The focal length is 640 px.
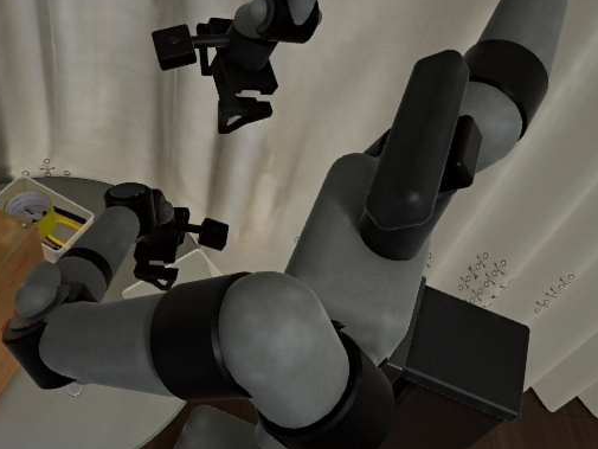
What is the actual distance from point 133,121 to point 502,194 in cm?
72.5

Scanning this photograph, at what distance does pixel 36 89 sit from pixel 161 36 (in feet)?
1.593

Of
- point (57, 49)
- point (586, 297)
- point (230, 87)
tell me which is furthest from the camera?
point (586, 297)

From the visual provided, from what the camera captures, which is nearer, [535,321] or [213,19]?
[213,19]

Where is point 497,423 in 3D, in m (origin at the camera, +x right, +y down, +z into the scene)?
(0.201, 0.201, 0.655)

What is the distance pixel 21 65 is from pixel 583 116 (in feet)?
3.034

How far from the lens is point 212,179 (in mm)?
1120

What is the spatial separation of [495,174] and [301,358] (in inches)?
31.01

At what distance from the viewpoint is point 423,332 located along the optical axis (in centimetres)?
66.0

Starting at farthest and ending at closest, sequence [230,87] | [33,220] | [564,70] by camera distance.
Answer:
[33,220] → [564,70] → [230,87]

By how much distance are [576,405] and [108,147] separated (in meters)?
1.664

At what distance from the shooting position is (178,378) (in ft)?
1.434

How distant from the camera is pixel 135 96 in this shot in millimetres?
1089

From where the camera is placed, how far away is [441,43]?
3.041ft

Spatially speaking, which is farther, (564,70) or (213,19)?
(564,70)

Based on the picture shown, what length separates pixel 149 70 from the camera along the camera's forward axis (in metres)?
1.042

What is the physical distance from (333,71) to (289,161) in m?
0.172

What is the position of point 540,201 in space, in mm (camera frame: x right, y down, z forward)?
(449, -42, 1196)

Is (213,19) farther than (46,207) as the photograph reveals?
No

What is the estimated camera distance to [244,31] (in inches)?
27.21

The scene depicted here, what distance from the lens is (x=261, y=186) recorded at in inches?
42.28

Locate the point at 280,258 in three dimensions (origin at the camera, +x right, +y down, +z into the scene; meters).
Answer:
(-0.041, 0.073, 1.363)

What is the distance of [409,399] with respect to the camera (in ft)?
2.229
